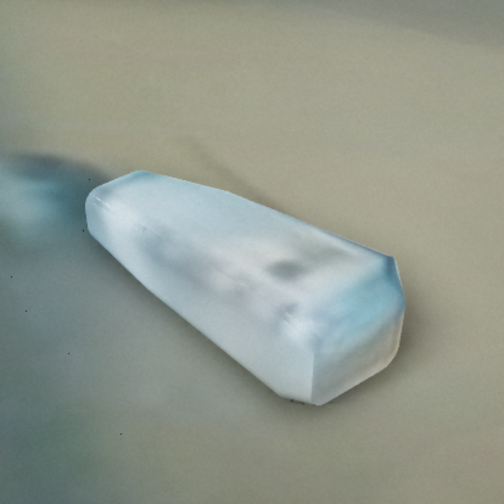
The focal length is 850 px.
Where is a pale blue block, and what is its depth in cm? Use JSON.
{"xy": [298, 343], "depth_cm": 13.3}
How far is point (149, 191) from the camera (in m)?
0.167
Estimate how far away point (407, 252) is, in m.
0.172
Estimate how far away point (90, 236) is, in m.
0.182
